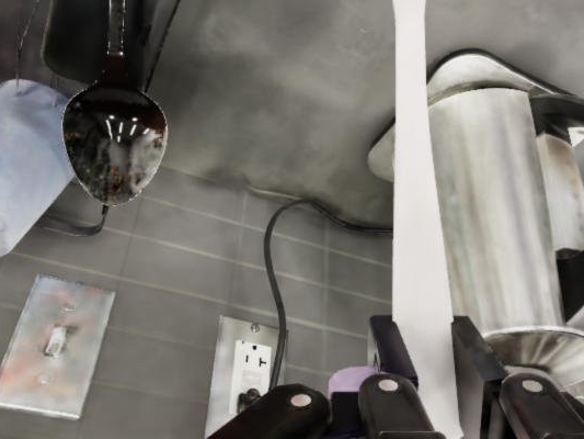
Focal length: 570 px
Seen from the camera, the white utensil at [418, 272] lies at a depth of 158 mm.
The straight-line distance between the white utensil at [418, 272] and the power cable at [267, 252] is 348 mm.
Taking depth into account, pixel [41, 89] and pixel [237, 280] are 243 mm apart.
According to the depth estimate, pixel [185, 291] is 533 mm from the camera.
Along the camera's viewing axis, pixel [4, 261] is 483 mm out.
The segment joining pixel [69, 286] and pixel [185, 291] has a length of 101 mm.
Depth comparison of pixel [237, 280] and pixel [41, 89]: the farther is pixel [237, 280].
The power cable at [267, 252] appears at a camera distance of 501 mm.
